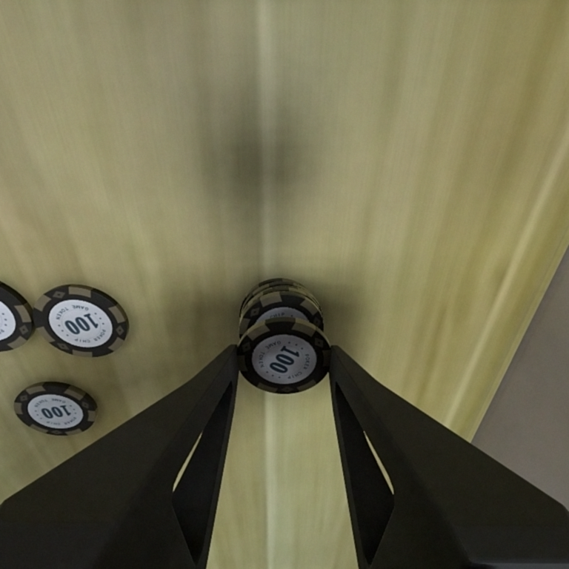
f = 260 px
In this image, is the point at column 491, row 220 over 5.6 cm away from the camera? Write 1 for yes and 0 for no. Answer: 1
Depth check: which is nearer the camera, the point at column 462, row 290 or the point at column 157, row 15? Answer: the point at column 157, row 15
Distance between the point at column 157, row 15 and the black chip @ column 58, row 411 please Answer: approx. 19.0 cm
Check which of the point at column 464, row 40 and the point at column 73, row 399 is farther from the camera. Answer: the point at column 73, row 399
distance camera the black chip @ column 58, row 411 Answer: approx. 14.6 cm
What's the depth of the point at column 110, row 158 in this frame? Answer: approx. 10.0 cm
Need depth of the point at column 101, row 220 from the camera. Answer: approx. 10.9 cm
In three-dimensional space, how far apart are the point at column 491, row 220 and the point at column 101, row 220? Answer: approx. 18.0 cm
